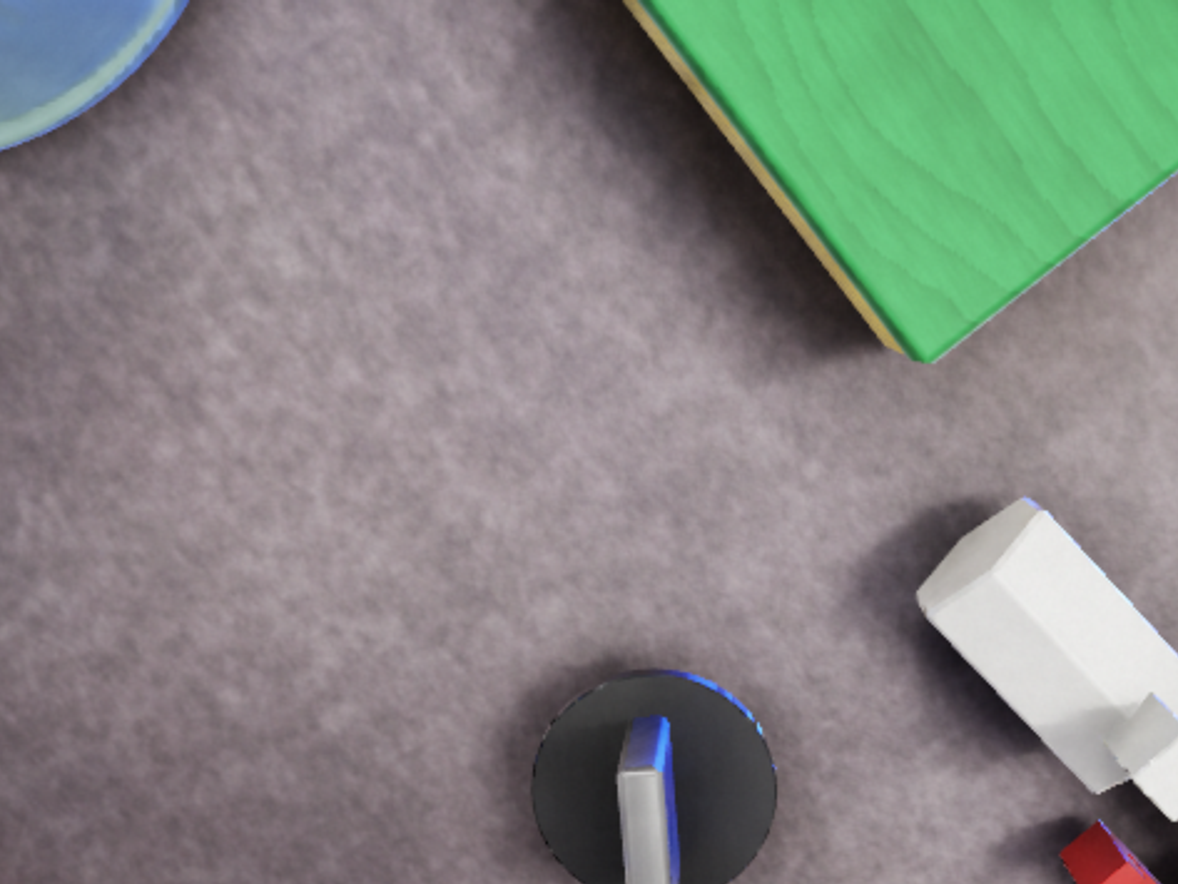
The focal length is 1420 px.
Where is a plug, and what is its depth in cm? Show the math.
Position in the image: (686, 798)
Endpoints: (569, 702), (740, 873)
Size in the image = sqrt((740 - 569)^2 + (873 - 702)^2) = 242 px
Actual size ≈ 3.0 cm
Depth = focal length * actual size / size in the image = 1420 * 3.0 / 242 = 17.6 cm
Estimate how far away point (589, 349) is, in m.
0.173
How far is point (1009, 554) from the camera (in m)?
0.157
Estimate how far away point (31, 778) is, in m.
0.185
